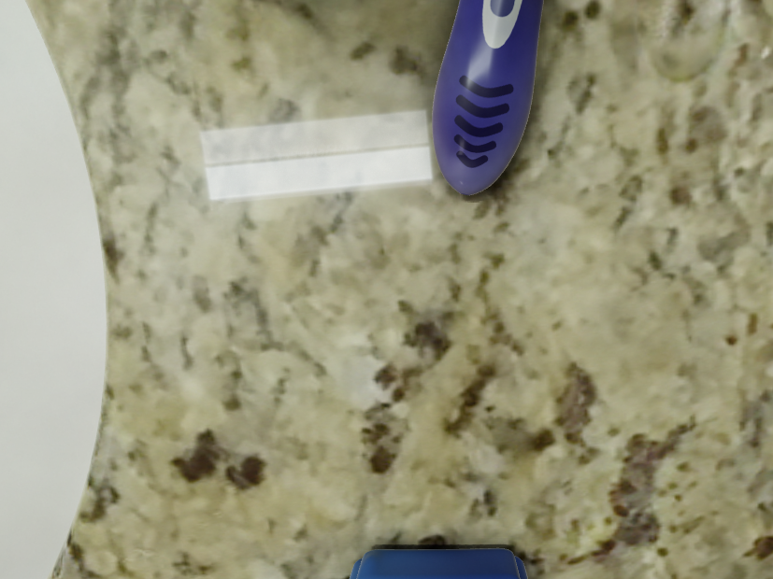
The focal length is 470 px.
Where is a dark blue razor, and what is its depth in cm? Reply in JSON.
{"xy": [492, 28], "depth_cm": 8.2}
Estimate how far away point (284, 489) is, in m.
0.110
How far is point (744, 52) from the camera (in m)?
0.096
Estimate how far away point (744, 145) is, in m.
0.099
